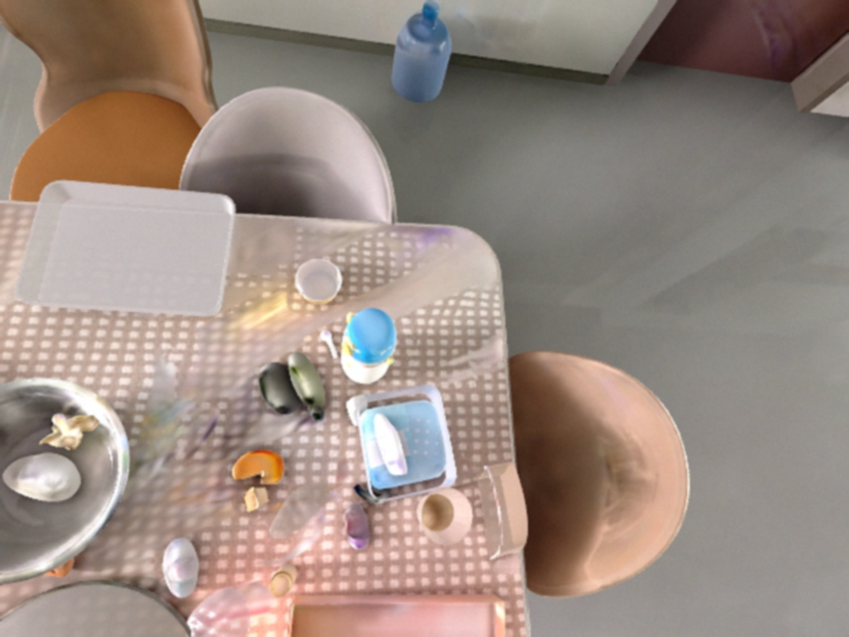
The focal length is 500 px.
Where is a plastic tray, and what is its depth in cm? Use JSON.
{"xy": [116, 263], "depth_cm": 82.7}
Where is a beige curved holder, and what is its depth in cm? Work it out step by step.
Pixel: (499, 494)
Endpoints: (496, 464), (511, 553)
Apparent size = √((511 − 496)² + (553 − 464)²) = 90 px
Physical size ≈ 13.3 cm
Depth = focal length × physical size ÷ apparent size = 500 × 13.3 ÷ 90 = 73.9 cm
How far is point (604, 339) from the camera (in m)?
1.76
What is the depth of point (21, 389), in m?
0.68
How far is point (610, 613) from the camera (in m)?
1.48
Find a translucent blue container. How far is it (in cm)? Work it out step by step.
Pixel: (394, 443)
Endpoints: (362, 451), (448, 433)
Apparent size = √((448 − 362)² + (451 − 433)²) = 88 px
Physical size ≈ 13.5 cm
Depth = focal length × physical size ÷ apparent size = 500 × 13.5 ÷ 88 = 76.7 cm
